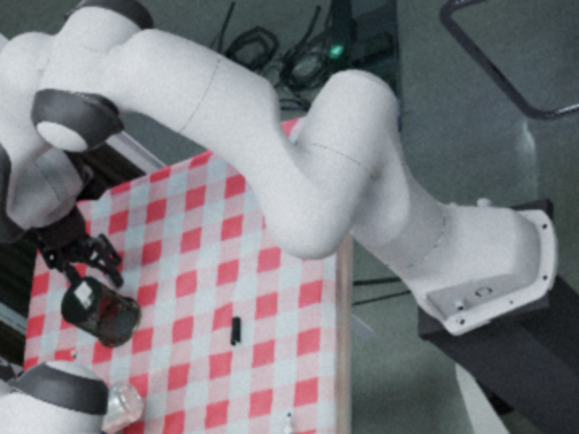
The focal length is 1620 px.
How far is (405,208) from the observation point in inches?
82.36

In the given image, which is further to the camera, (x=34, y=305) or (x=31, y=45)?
(x=34, y=305)

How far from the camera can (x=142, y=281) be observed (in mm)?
2665

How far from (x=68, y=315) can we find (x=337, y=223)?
73.9 cm

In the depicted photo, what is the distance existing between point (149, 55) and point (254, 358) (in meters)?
0.653

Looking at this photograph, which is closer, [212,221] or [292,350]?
[292,350]

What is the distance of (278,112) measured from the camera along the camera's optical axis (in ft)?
6.537

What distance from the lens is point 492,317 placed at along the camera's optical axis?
2211 millimetres

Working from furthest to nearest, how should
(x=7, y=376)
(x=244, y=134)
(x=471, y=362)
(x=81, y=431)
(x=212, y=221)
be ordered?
(x=212, y=221)
(x=471, y=362)
(x=7, y=376)
(x=244, y=134)
(x=81, y=431)

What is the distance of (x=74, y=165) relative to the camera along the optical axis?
2.385m

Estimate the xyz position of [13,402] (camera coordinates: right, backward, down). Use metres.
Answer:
(-0.317, -1.874, 0.213)

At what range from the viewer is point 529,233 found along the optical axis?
220.4 centimetres

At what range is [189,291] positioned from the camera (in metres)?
2.592

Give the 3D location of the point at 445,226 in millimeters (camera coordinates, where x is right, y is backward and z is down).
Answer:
(209, -2162, 13)

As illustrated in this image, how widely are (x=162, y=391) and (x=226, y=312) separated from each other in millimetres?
160

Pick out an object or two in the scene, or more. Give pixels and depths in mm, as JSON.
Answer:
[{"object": "black mesh pen holder", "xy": [104, 323], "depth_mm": 2584}]

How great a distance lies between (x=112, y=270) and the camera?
2543 millimetres

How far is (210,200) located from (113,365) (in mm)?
310
